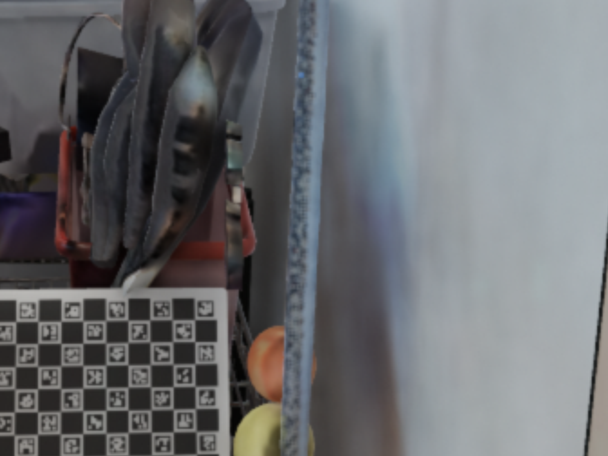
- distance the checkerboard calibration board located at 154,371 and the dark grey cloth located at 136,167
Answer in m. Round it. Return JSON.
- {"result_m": 0.2}
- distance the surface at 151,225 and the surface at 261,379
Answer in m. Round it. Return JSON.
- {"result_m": 0.2}
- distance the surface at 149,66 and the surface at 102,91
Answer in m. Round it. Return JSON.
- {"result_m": 0.3}
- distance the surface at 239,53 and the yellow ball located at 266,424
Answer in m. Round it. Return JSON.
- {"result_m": 0.3}
